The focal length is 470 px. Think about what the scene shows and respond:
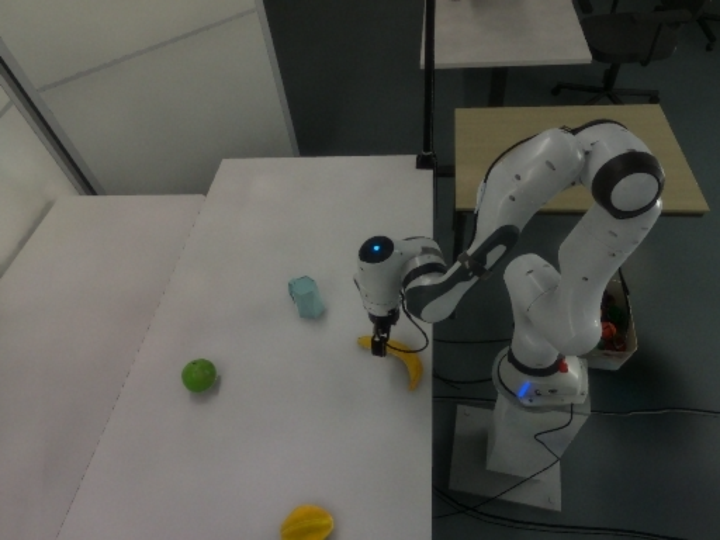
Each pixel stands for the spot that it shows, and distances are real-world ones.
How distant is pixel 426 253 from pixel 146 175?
165.8 cm

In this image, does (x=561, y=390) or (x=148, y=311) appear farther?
(x=148, y=311)

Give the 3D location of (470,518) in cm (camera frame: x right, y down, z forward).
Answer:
(38.3, 86.1, 164.8)

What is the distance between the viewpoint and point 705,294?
2.112 meters

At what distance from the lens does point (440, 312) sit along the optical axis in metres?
0.904

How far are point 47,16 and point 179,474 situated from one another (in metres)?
1.547

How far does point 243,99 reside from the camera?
7.148 ft

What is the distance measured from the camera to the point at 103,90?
1.824 meters

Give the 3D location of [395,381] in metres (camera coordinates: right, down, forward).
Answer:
(0.089, 0.277, 1.177)

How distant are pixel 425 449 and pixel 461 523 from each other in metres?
0.771

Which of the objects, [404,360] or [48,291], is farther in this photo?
[48,291]

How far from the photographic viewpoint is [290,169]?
1749 millimetres

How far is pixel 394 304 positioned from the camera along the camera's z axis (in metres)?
1.018

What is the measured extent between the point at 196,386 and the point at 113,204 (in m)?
0.913

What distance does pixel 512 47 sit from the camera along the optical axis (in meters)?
2.205

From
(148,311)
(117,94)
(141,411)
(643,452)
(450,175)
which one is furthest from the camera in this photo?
(450,175)

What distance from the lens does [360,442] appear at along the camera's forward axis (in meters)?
1.091

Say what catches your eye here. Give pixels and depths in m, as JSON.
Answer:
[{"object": "light blue mug", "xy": [311, 298], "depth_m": 1.266}, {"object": "green fruit", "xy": [201, 374], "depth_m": 1.166}]
